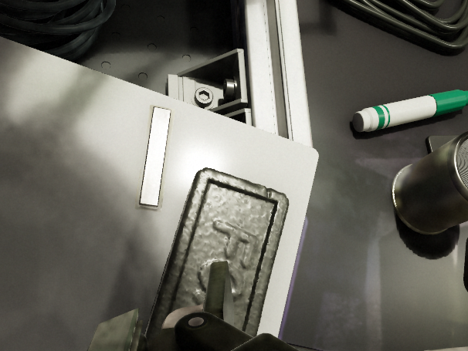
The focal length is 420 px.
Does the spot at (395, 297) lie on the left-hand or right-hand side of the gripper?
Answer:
right
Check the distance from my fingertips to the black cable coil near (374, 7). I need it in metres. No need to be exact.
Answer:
about 0.29 metres
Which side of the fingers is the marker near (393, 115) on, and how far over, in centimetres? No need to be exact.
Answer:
right: 8 centimetres
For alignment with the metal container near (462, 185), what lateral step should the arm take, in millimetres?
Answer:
right: 99 millimetres
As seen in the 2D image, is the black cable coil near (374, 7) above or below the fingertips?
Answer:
above
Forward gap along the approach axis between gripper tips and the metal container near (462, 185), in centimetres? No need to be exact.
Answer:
about 10 centimetres
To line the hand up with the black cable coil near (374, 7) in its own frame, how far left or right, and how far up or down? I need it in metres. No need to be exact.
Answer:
right: 0.07 metres / up: 0.12 metres
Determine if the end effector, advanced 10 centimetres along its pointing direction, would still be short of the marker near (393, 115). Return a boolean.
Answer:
true
